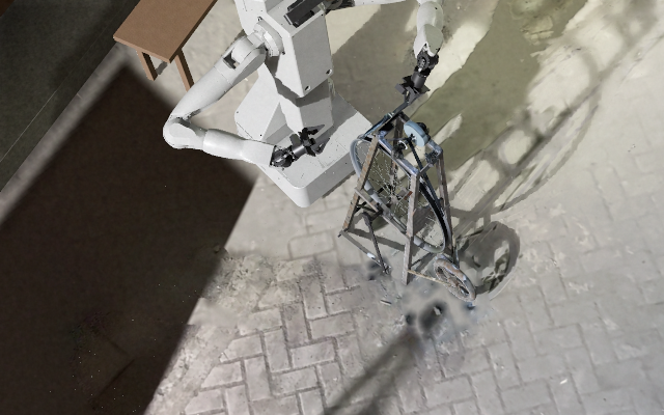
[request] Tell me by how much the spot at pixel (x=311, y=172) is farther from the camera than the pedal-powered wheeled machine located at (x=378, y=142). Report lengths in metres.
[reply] roughly 0.72 m
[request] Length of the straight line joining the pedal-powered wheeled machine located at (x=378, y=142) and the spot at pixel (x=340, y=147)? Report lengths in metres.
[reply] roughly 0.78 m
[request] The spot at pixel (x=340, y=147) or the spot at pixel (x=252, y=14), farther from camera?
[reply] the spot at pixel (x=340, y=147)
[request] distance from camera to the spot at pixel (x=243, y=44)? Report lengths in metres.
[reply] roughly 4.19 m
